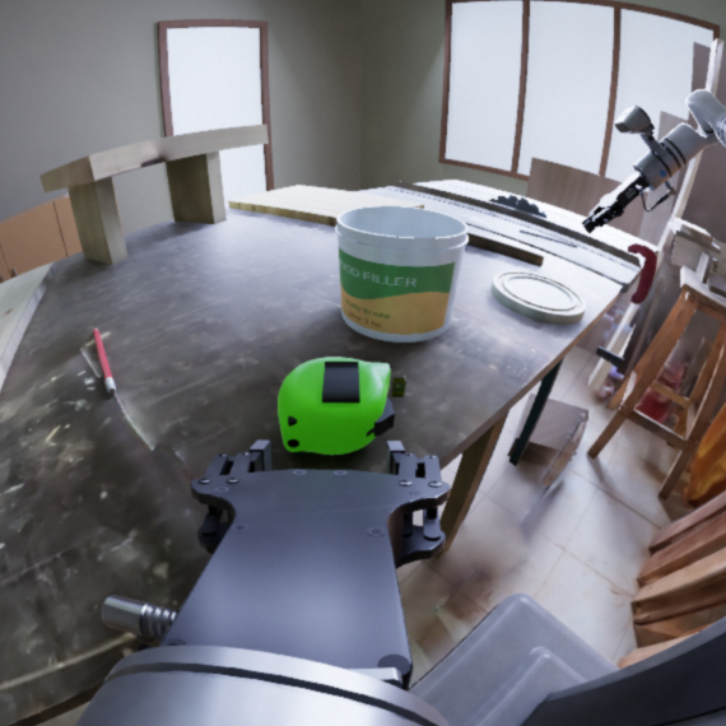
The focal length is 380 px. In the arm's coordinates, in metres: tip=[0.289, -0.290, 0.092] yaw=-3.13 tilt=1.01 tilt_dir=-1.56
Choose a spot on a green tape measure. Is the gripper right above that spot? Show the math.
Green tape measure: pixel (324, 409)
Where the gripper would land: (329, 476)
Offset right in the picture ≈ -0.002 m
Offset up in the picture ≈ 0.018 m
Picture right, in the arm's axes = (cos(yaw), sin(yaw)) = (cos(-3.13), sin(-3.13)) = (-1.000, -0.012)
Picture up, in the arm's axes = (-sin(yaw), cos(yaw)) = (0.012, -1.000)
Move = offset right × picture right + offset up × picture up = -0.002 × (-1.000, -0.012) + 0.018 × (0.012, -1.000) = (0.002, -0.018) m
Goal = tip + move = (0.289, -0.290) + (0.002, -0.018) = (0.291, -0.308) m
Distance to move = √(0.002² + (-0.018)²) = 0.018 m
Lined up (within 0.02 m)? 0.018 < 0.02, so yes
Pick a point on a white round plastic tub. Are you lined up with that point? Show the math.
White round plastic tub: pixel (408, 246)
Where the gripper would land: (329, 476)
Offset right in the picture ≈ 0.052 m
Offset up in the picture ≈ 0.131 m
Picture right, in the arm's axes = (cos(yaw), sin(yaw)) = (cos(-3.13), sin(-3.13)) = (-1.000, -0.012)
Picture up, in the arm's axes = (-sin(yaw), cos(yaw)) = (0.012, -1.000)
Move = offset right × picture right + offset up × picture up = 0.052 × (-1.000, -0.012) + 0.131 × (0.012, -1.000) = (-0.050, -0.132) m
Goal = tip + move = (0.289, -0.290) + (-0.050, -0.132) = (0.239, -0.422) m
Distance to move = √((-0.050)² + (-0.132)²) = 0.141 m
Lined up (within 0.02 m)? 0.141 ≥ 0.02, so no
